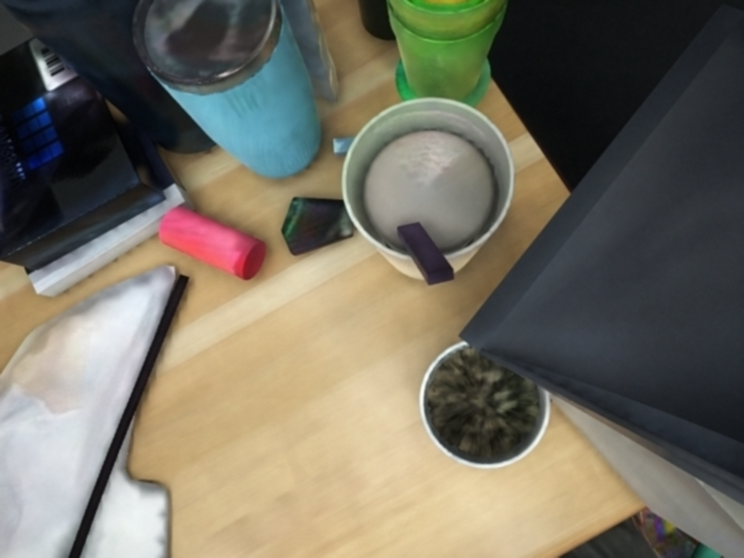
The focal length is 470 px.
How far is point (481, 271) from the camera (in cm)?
37.9
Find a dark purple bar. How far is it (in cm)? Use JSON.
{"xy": [424, 257], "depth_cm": 24.9}
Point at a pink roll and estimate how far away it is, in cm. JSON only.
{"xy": [219, 240], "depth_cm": 37.3}
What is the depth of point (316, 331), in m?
0.385
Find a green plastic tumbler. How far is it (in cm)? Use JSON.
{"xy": [443, 27], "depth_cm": 30.1}
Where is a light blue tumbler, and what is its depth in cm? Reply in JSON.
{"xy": [286, 120], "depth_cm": 32.5}
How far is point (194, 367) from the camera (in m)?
0.391
